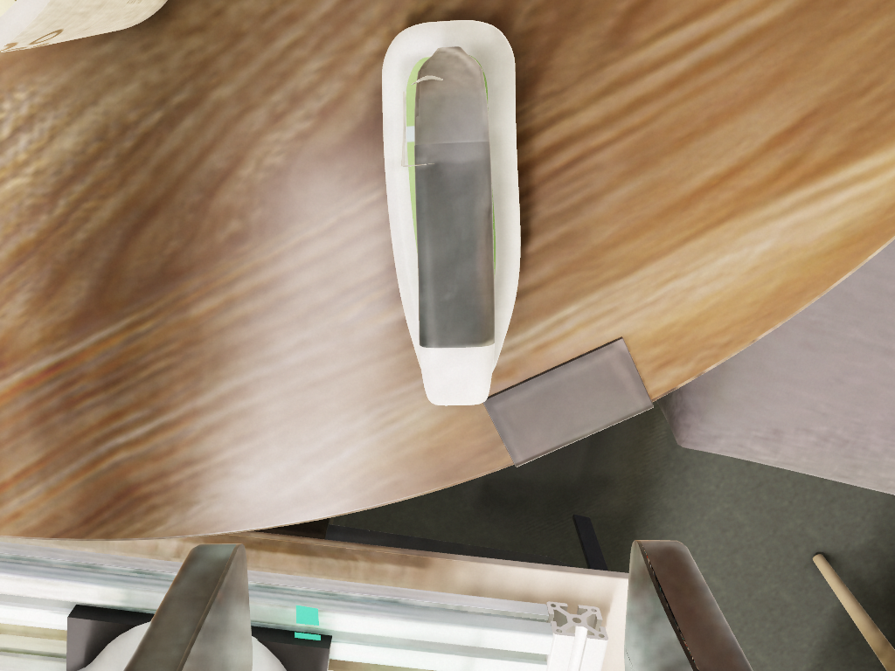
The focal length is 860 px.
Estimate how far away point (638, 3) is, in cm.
25.3
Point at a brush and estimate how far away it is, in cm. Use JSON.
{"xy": [472, 146], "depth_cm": 20.0}
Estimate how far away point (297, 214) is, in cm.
27.1
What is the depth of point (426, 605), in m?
0.589
